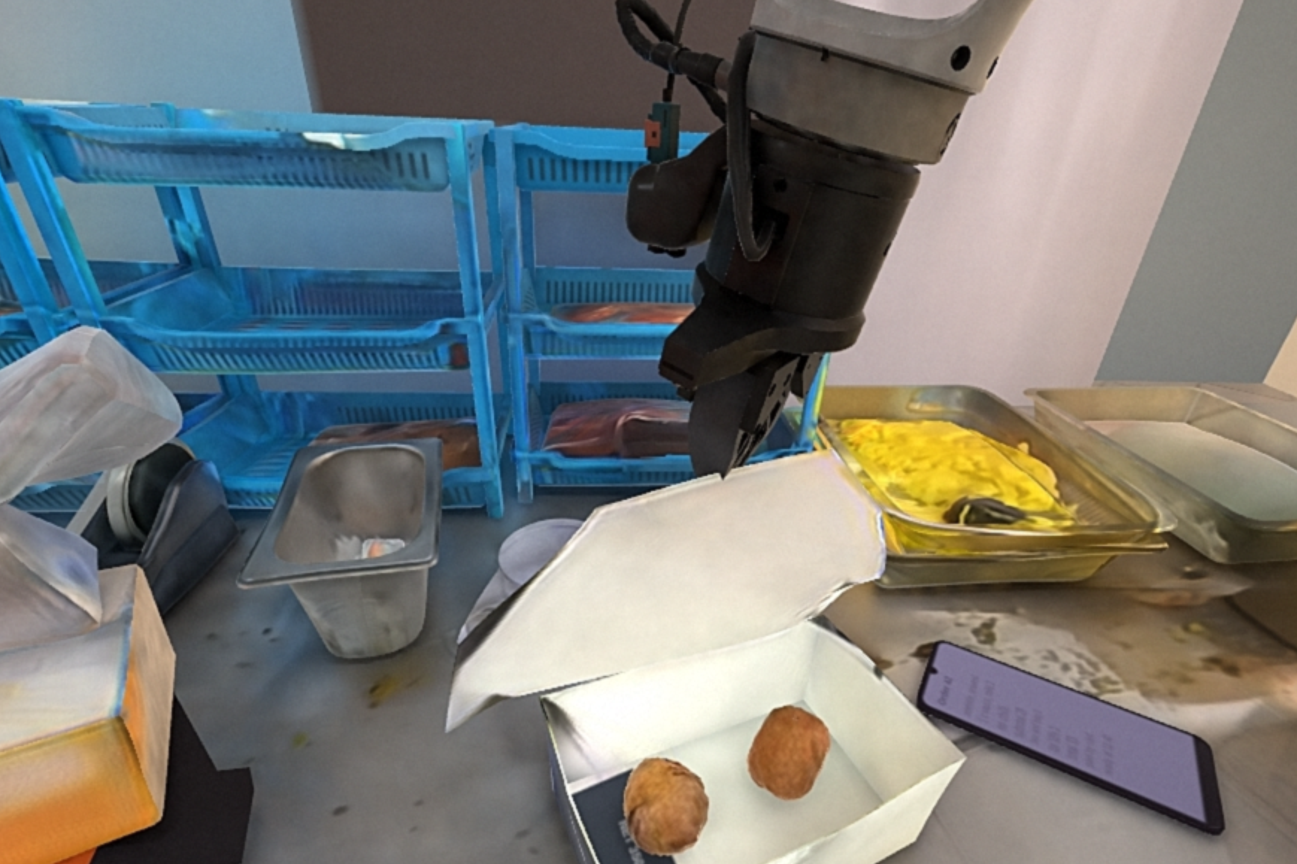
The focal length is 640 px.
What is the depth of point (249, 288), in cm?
65.0
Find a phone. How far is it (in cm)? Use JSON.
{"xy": [1042, 733], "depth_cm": 40.9}
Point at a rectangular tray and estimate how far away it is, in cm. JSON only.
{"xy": [967, 405], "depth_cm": 76.9}
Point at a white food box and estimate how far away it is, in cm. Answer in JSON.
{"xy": [721, 581], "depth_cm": 33.6}
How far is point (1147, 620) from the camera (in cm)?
51.9
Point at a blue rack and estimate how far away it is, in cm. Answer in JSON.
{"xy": [260, 443], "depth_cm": 70.1}
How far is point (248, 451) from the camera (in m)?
0.679
